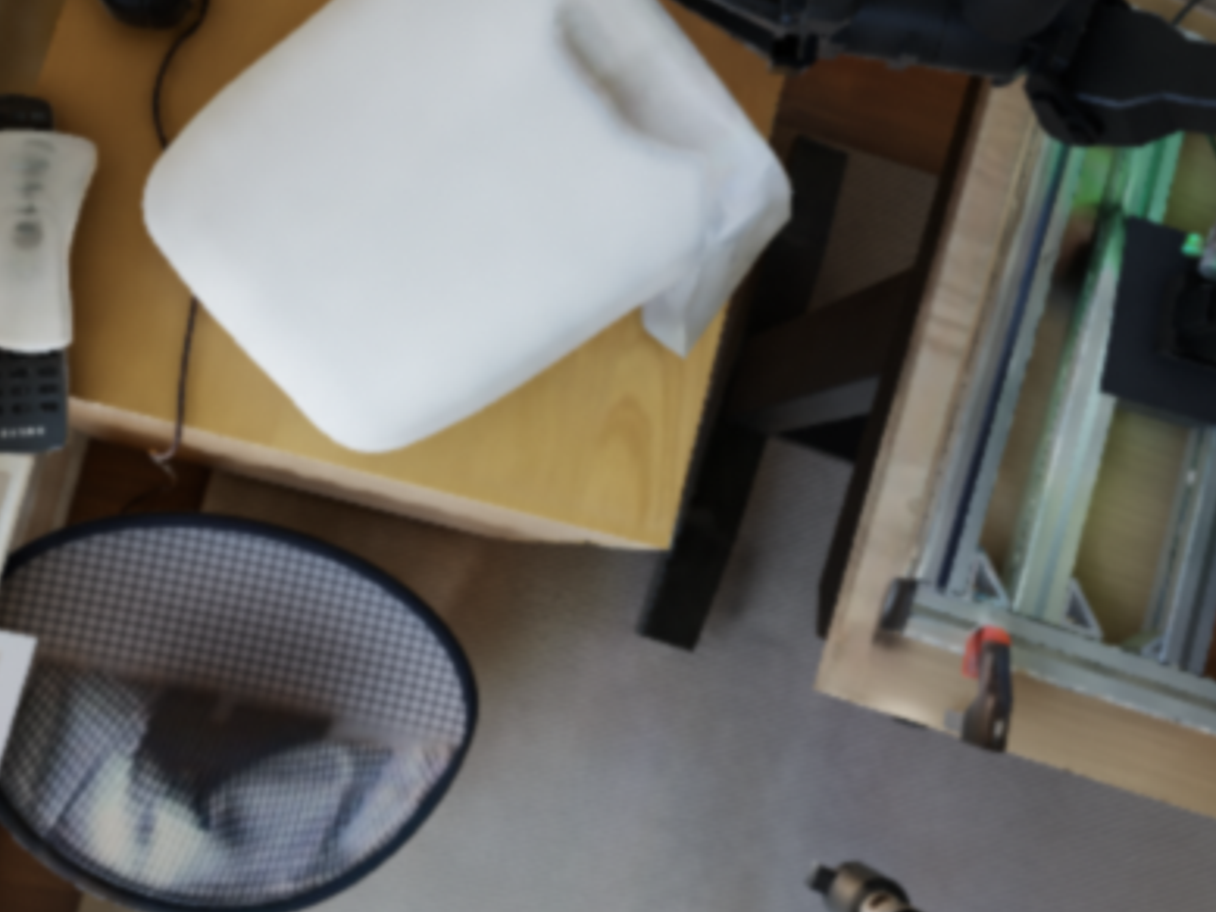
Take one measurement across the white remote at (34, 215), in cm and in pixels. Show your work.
Real size ≈ 13.0 cm
Opposite edges: (34, 131), (34, 352)
Size in the image = 352 - 131 = 221 px
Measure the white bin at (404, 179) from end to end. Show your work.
Real size ≈ 23.7 cm
Opposite edges: (215, 320), (577, 79)
Size in the image = √((577 - 215)² + (320 - 79)²) = 435 px
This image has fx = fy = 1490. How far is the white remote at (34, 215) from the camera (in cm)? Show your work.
Depth = focal length × real size / size in the image = 1490 × 13.0 / 221 = 87.6 cm
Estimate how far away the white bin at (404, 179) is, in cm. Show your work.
Depth = focal length × real size / size in the image = 1490 × 23.7 / 435 = 81.2 cm
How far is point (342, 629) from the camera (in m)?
1.225
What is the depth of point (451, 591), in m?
1.696
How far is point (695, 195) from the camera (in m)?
0.832
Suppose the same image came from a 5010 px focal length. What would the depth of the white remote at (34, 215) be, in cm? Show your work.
Depth = focal length × real size / size in the image = 5010 × 13.0 / 221 = 294.7 cm
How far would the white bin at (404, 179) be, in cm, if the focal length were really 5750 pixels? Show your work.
Depth = focal length × real size / size in the image = 5750 × 23.7 / 435 = 313.3 cm
